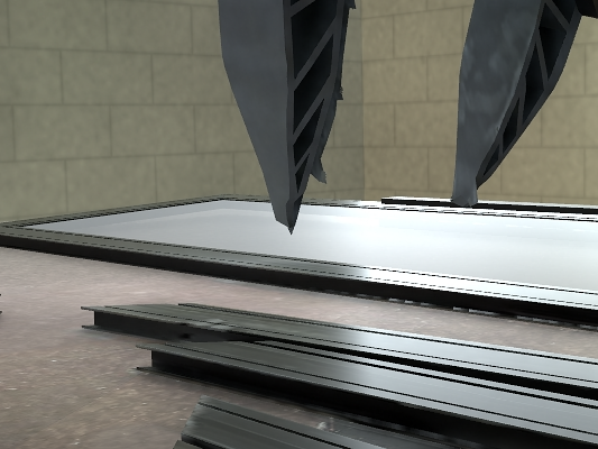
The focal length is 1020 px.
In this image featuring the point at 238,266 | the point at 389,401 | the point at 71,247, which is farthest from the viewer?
the point at 71,247

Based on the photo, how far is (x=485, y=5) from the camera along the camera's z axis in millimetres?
279

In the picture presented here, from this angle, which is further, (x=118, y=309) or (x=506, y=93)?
(x=118, y=309)

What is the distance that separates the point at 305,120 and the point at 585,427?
158 millimetres

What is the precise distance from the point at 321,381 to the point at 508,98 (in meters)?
0.160

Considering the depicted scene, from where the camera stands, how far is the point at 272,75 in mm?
224

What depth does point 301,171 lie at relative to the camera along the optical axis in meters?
0.241

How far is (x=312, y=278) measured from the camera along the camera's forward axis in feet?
2.244

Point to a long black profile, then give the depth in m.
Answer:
[235,369], 0.430 m

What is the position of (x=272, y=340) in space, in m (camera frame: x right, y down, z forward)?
(-0.013, 0.055, 0.485)

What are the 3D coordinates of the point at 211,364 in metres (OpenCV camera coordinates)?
(-0.038, 0.060, 0.440)

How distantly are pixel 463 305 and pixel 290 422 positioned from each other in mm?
275

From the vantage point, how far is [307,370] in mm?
410

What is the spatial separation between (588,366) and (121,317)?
26.0cm

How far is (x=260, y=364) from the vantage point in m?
0.424

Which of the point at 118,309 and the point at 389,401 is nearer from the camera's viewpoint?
the point at 389,401

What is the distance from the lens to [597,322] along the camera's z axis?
1.749 ft

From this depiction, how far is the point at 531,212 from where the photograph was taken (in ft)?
3.118
